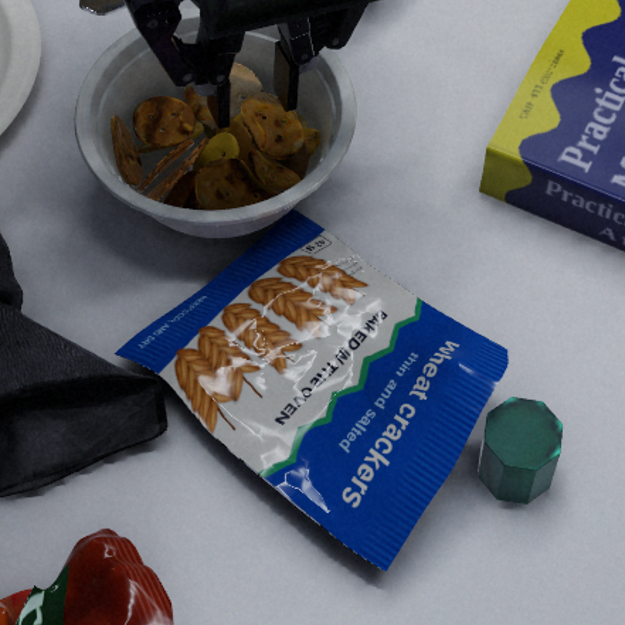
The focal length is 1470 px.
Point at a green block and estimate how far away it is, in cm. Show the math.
Pixel: (522, 466)
Opposite edges: (512, 501), (529, 399)
Apparent size = sqrt((529 - 512)**2 + (501 - 399)**2) = 103 px
True size ~ 5.3 cm
Depth = focal length * true size / apparent size = 1470 * 5.3 / 103 = 75.6 cm
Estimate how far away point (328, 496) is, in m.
0.717
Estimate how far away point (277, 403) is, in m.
0.751
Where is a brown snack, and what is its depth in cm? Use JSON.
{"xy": [294, 143], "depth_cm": 83.1}
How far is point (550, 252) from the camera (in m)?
0.832
